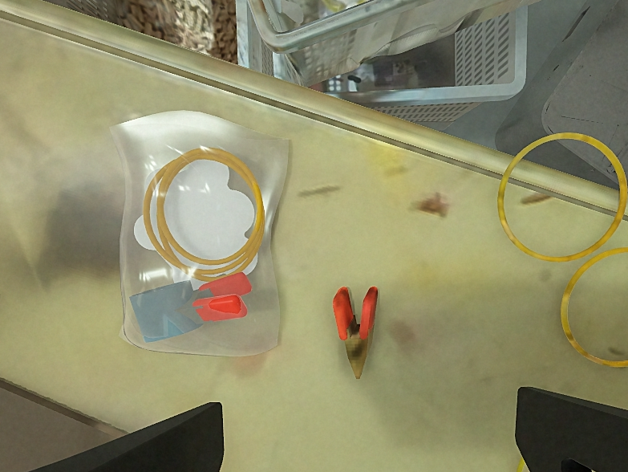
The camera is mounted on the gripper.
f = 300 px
Query: Depth of the clear kit bag at 221,285 from the viewer?
Result: 0.104 m from the camera.
Query: How far away from the viewer does the point at 416,13 sit?
Result: The camera is 0.393 m from the point at 416,13.
Query: Out of the point at 528,99 and the red clip at 357,353, which is closer in?
Result: Should be the red clip at 357,353.
